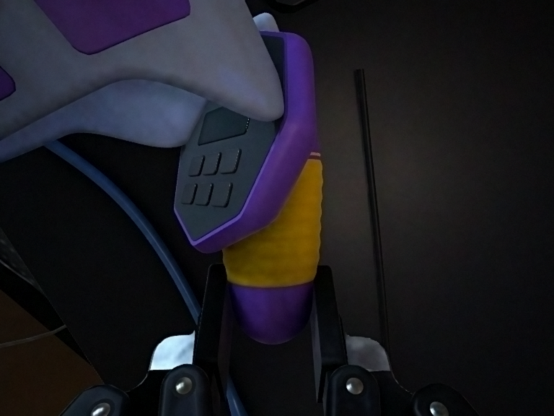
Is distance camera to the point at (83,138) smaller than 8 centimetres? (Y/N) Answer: N.
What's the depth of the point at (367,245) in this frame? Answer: Approximately 20.5 centimetres.
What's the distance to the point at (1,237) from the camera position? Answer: Approximately 85.1 centimetres.
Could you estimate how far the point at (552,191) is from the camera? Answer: Approximately 20.7 centimetres.
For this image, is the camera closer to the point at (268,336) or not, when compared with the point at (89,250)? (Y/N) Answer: Y.
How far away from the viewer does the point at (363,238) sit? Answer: Approximately 20.4 centimetres.
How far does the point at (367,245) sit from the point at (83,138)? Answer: Approximately 14.7 centimetres.
